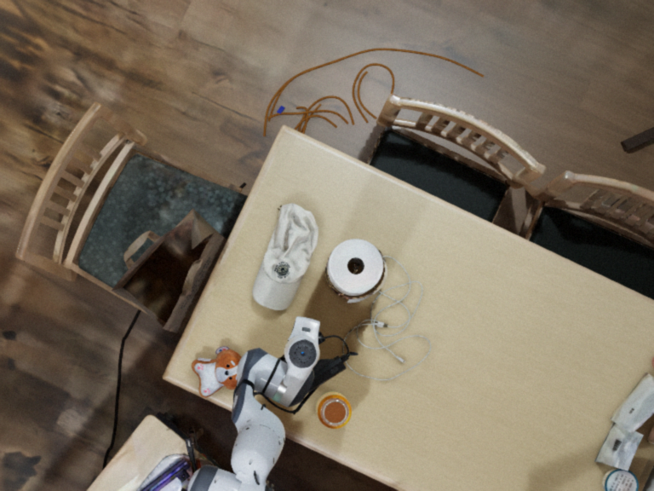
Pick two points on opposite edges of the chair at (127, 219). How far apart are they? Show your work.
Actual size ≈ 42.4 cm
Edges: (91, 281), (166, 156)
Size in the image = √((166 - 91)² + (281 - 156)²) = 146 px
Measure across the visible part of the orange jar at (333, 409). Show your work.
Actual size ≈ 8.9 cm
Edges: (318, 417), (349, 402)
Size in the image = √((349 - 318)² + (417 - 402)²) = 34 px
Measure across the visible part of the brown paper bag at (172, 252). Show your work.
Actual size ≈ 31.7 cm
Edges: (144, 310), (194, 209)
Size in the image = √((194 - 144)² + (310 - 209)²) = 113 px
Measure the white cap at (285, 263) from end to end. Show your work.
Actual size ≈ 27.9 cm
Edges: (271, 308), (303, 208)
Size in the image = √((303 - 271)² + (308 - 208)²) = 105 px
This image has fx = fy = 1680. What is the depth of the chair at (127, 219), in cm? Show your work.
Depth = focal length · actual size / size in the image = 1680 · 42.4 / 146 = 487.9 cm
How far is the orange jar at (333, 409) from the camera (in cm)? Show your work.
Depth = focal length · actual size / size in the image = 1680 · 8.9 / 34 = 439.8 cm
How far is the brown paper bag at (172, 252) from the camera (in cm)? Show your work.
Depth = focal length · actual size / size in the image = 1680 · 31.7 / 113 = 471.3 cm
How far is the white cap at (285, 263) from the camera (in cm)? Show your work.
Depth = focal length · actual size / size in the image = 1680 · 27.9 / 105 = 446.4 cm
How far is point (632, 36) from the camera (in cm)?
536.8
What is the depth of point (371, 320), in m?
4.53
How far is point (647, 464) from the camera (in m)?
4.54
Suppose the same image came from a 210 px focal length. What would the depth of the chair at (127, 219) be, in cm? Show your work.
Depth = focal length · actual size / size in the image = 210 · 42.4 / 146 = 61.0 cm
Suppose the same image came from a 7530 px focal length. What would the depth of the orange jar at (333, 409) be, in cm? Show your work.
Depth = focal length · actual size / size in the image = 7530 · 8.9 / 34 = 1971.1 cm
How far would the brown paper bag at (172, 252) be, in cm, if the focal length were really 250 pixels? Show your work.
Depth = focal length · actual size / size in the image = 250 · 31.7 / 113 = 70.1 cm
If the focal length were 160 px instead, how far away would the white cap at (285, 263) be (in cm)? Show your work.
Depth = focal length · actual size / size in the image = 160 · 27.9 / 105 = 42.5 cm
